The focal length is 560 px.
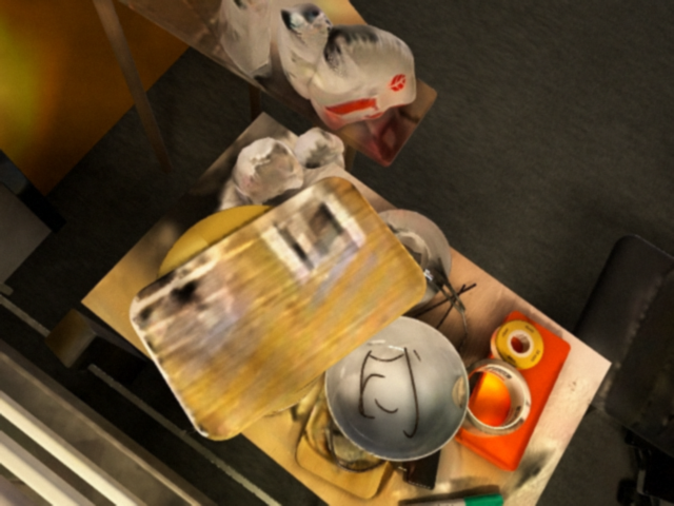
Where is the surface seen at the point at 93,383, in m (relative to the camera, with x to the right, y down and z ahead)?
(-0.700, 0.374, 1.597)

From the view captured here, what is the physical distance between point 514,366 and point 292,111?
144.3 centimetres

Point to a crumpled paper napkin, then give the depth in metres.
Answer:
[259, 166], 0.794 metres

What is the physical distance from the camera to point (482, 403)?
0.744 meters

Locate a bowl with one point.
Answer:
(440, 365)

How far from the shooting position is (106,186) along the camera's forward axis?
5.902ft

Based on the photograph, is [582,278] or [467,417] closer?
[467,417]

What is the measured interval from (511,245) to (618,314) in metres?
0.582

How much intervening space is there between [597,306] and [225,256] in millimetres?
1124

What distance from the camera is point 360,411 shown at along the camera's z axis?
727 millimetres

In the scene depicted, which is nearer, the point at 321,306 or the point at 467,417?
the point at 321,306

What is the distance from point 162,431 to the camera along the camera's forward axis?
1.575 meters

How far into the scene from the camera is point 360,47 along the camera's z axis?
0.871 m

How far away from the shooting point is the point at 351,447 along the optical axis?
727 millimetres

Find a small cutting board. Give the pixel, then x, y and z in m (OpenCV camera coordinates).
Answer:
[368, 484], at (0.040, 0.297, 0.715)

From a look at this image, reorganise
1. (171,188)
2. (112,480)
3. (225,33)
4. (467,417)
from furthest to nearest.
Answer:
1. (171,188)
2. (225,33)
3. (467,417)
4. (112,480)

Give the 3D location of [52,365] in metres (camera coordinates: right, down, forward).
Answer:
(-0.820, 0.323, 1.602)

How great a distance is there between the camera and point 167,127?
1892 mm

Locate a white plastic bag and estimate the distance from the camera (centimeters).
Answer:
(358, 90), 89.0 centimeters

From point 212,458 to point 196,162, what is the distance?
1013mm

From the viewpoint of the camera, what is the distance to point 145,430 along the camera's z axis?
1.571 meters

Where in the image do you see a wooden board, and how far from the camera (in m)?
(237, 295), 0.491 m

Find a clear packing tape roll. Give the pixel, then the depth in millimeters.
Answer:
[522,389], 704 millimeters
